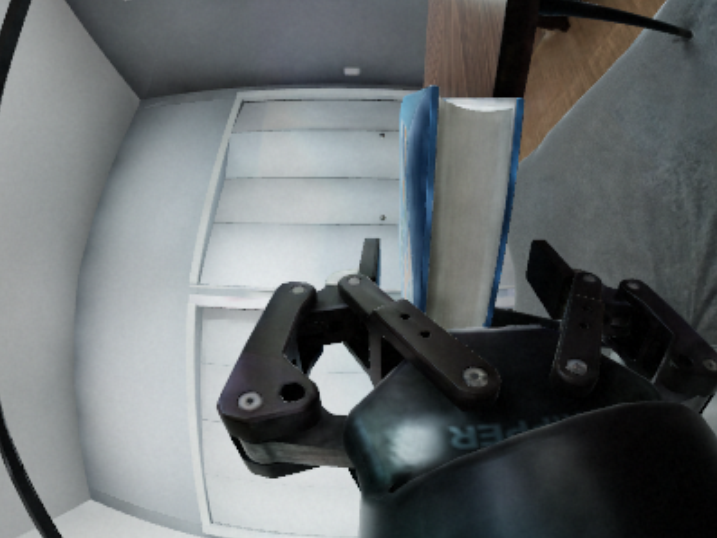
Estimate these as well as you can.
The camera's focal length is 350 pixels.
Could you figure out which of the spot at pixel [537, 286] and the spot at pixel [432, 446] is farther away? Answer in a sentence. Answer: Out of the spot at pixel [537, 286] and the spot at pixel [432, 446], the one further from the camera is the spot at pixel [537, 286].
Could you figure out which of the spot at pixel [714, 20] and the spot at pixel [407, 434] is farther away? Answer in a sentence. Answer: Out of the spot at pixel [714, 20] and the spot at pixel [407, 434], the one further from the camera is the spot at pixel [714, 20].
Could you figure out which of the spot at pixel [495, 176] and the spot at pixel [698, 51] is farther away? Answer in a sentence. Answer: Out of the spot at pixel [495, 176] and the spot at pixel [698, 51], the one further from the camera is the spot at pixel [698, 51].
How far from the camera would you say the spot at pixel [716, 24] is? Answer in a sentence. Answer: The camera is separated from the spot at pixel [716, 24] by 23.8 centimeters.
how far is the spot at pixel [537, 286] from the spot at pixel [714, 20] in real life
Answer in a sentence. Answer: Taking depth into account, the spot at pixel [714, 20] and the spot at pixel [537, 286] are 65.0 centimeters apart.
